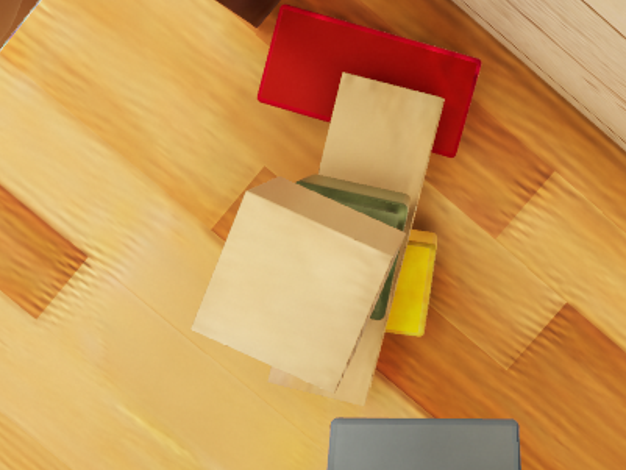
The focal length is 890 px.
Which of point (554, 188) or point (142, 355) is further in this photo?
point (142, 355)

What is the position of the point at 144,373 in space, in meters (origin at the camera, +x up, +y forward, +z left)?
(-0.046, 0.305, 0.055)

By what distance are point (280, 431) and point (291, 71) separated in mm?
122

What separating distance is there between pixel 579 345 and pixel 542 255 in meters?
0.033

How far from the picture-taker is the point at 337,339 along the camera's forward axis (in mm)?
166

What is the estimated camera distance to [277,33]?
0.836ft

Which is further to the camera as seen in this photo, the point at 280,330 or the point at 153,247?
the point at 153,247

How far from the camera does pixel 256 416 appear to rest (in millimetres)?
303

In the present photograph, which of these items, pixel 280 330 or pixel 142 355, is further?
pixel 142 355

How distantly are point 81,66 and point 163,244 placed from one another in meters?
0.063

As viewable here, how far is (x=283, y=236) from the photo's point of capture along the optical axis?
0.165m

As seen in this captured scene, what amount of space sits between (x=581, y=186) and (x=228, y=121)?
116 millimetres

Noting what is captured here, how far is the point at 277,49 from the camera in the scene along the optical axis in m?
0.256

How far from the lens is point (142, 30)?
0.291m

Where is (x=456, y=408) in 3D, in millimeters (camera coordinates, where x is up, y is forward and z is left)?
(-57, 295, -48)

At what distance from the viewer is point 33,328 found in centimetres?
30.8

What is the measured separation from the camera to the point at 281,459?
0.996 feet
